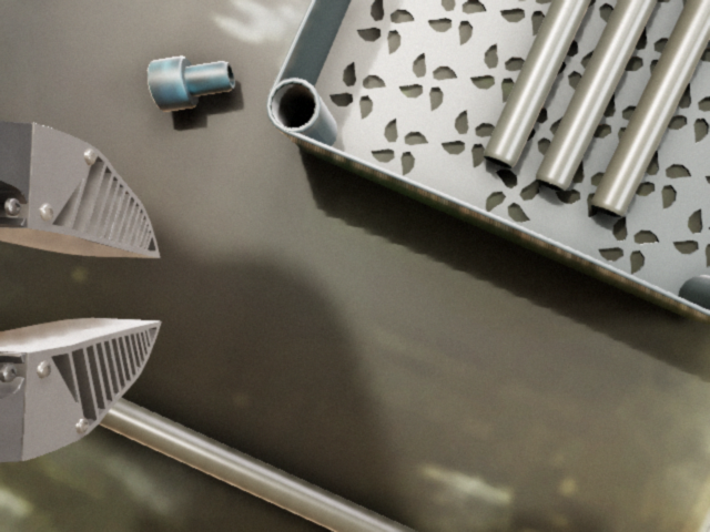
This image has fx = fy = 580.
Find the distance between the small stepped cylinder at x=171, y=73 and the camera. Answer in m. Roughly is fine.
0.23 metres
Find the distance between the metallic grey pole at x=174, y=446 and the camera. Answer in m. Roughly is fine.
0.24 metres
Find the distance between the spot at pixel x=594, y=398 and the camera. Answer in m. Roughly is fine.
0.24 metres
